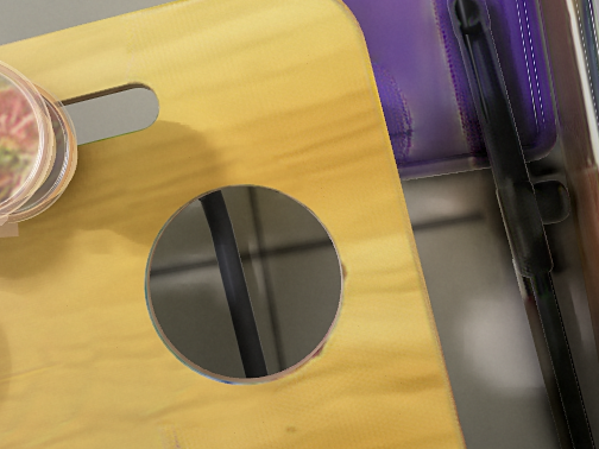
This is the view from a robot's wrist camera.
Operator: How far off is the long black rod near [523, 196] from whoever took this picture? Measure in m. Leave out the unit.
Robot: 0.499
Operator: Find the distance between the spot at [260, 24] and the camera. Measure in m. Leave out the unit.
Robot: 0.296
Operator: what is distance between the spot at [510, 219] and the long black rod near [523, 196]
Measure in m. Leave out the unit.
Robot: 0.017
Operator: From the camera, how far is the spot at [52, 63]? Measure in m. Leave out the unit.
Robot: 0.293
Operator: What is the depth value of the spot at [266, 416]? Measure in m. Leave out the unit.
Robot: 0.299
Operator: Depth estimate for the spot at [389, 35], please. Measure in m. Leave out the unit.
Robot: 0.520
Operator: Which is farther away in this picture, the spot at [562, 415] or the spot at [314, 352]?
Robot: spot at [562, 415]
Operator: distance camera the spot at [510, 219]
Measure in m. Leave out the unit.
Robot: 0.504
